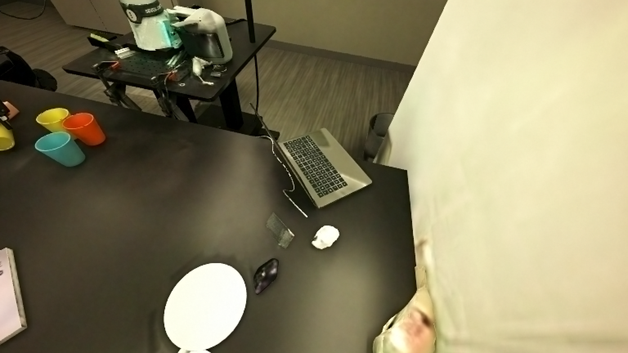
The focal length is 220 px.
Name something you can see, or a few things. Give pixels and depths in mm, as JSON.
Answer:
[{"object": "orange cup", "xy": [81, 124], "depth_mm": 723}, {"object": "laptop", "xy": [322, 155], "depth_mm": 794}, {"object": "plastic bag", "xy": [408, 339], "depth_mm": 429}, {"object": "translucent plastic packet", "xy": [280, 230], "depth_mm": 616}, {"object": "white rounded housing", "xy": [210, 27], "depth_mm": 778}, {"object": "clamp", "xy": [169, 109], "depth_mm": 852}]

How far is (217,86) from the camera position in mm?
848

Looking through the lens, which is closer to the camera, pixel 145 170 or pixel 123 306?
pixel 123 306

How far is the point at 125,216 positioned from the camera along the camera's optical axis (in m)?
0.600

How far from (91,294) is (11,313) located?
127mm

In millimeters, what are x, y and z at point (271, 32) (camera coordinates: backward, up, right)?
(-1204, 788, -234)

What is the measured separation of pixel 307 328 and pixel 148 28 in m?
1.100

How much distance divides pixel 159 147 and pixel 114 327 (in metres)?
0.526

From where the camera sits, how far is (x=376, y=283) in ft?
1.826

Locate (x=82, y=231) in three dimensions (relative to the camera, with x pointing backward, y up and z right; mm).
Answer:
(-566, -142, -595)

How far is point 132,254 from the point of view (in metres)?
0.544

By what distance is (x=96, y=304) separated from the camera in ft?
1.564

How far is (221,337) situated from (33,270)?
0.465 m

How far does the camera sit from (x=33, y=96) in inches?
33.79

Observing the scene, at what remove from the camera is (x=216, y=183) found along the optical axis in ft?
2.275

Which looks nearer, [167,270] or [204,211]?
[167,270]

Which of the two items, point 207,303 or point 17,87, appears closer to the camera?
point 207,303

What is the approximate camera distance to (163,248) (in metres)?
0.559
